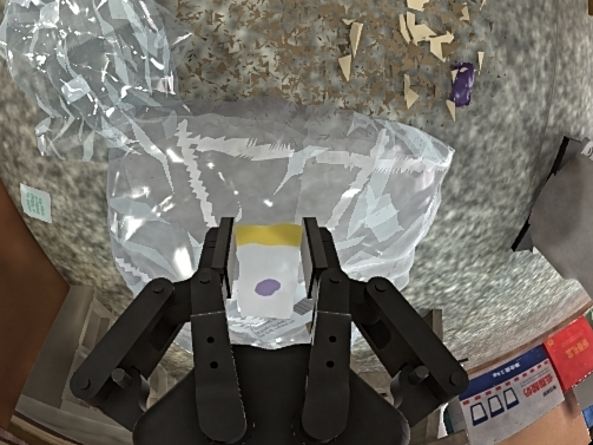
To reach the clear plastic wrappers seen at (77,46), the hand has to go left.
To reach the small square packet seen at (31,200), the hand has to go left.
The remaining forward travel before the fingers are even with the small square packet seen at (31,200) is 8.4 centimeters.
Along the gripper's pointing direction, the clear plastic wrappers seen at (77,46) lies ahead of the fingertips by 6.7 centimeters.
